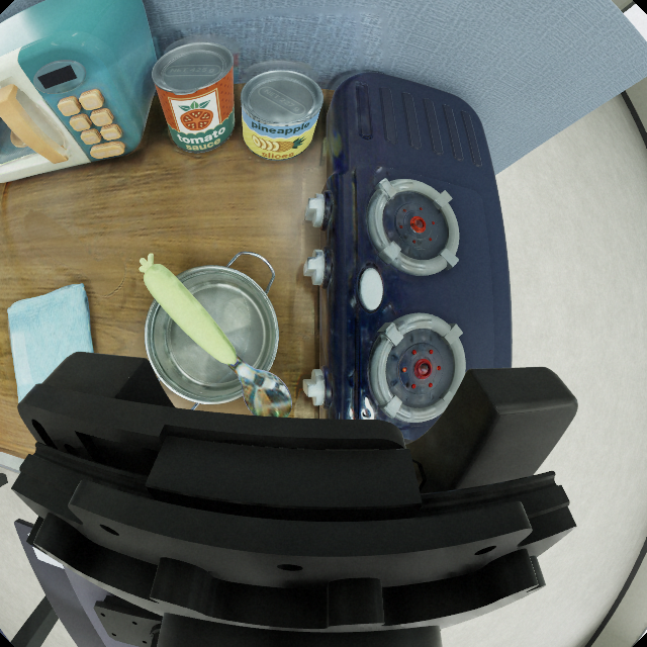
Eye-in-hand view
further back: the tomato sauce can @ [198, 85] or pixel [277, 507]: The tomato sauce can @ [198, 85]
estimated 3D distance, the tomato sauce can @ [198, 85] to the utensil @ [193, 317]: 17 cm
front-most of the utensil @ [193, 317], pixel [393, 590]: Pixel [393, 590]
